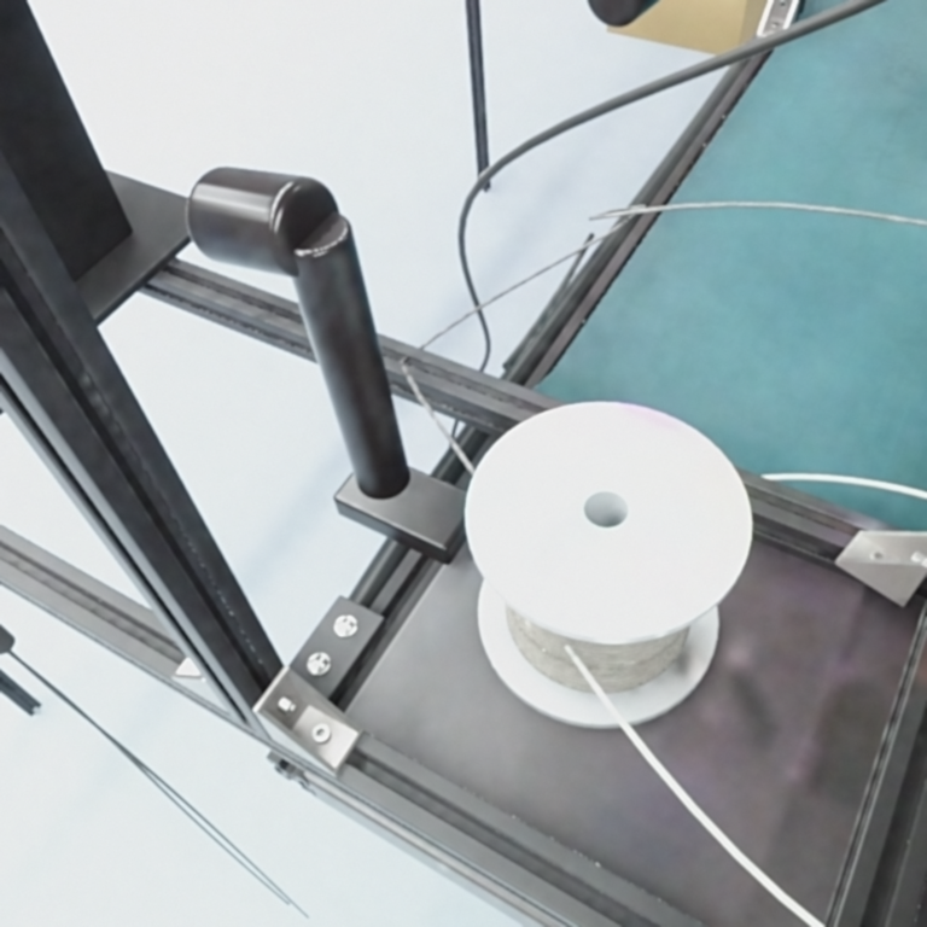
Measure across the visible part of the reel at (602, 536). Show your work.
Real span ≈ 12.4 cm
Edges: (542, 713), (646, 409)
Apparent span = √((646 - 542)² + (713 - 409)²) = 321 px
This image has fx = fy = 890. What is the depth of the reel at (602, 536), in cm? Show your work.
Distance from the camera = focal length × real span / apparent span = 890 × 12.4 / 321 = 34.4 cm
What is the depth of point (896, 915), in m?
0.259
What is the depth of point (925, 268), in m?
0.480
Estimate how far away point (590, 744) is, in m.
0.342
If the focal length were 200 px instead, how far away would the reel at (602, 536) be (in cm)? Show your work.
Distance from the camera = focal length × real span / apparent span = 200 × 12.4 / 321 = 7.7 cm
